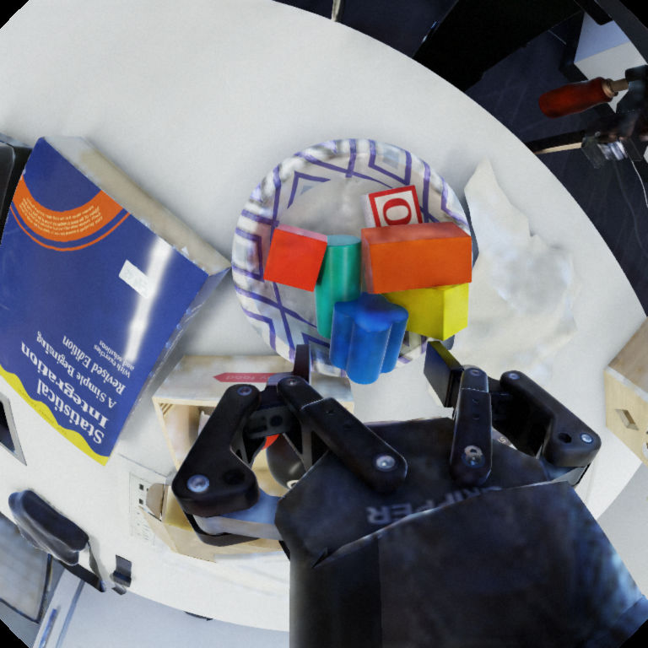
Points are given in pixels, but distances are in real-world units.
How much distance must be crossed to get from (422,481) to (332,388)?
120 mm

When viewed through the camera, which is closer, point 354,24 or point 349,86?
point 349,86

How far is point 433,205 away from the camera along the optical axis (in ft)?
0.557

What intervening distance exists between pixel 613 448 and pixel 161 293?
69.3cm

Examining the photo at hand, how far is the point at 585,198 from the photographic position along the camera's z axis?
87.8 cm

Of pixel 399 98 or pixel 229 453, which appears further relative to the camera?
pixel 399 98

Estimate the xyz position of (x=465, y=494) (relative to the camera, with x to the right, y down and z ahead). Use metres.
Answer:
(0.037, 0.045, 0.065)

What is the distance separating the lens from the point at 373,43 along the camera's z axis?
152mm

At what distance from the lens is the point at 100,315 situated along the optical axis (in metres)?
0.167

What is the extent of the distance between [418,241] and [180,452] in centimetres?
21.8

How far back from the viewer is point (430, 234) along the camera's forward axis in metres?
0.152

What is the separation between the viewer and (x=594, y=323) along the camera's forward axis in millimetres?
239

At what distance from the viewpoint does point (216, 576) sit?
35.0 centimetres

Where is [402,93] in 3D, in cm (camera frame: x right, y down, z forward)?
(5.7, -16.6, 16.7)

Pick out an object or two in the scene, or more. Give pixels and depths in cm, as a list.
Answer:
- orange-red block (442,266): 15.3 cm
- red cube (294,267): 16.1 cm
- black bag (49,523): 29.7 cm
- blue book (70,256): 15.0 cm
- blue block (364,322): 15.9 cm

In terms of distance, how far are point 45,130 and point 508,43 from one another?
0.442 meters

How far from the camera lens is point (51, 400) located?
193 mm
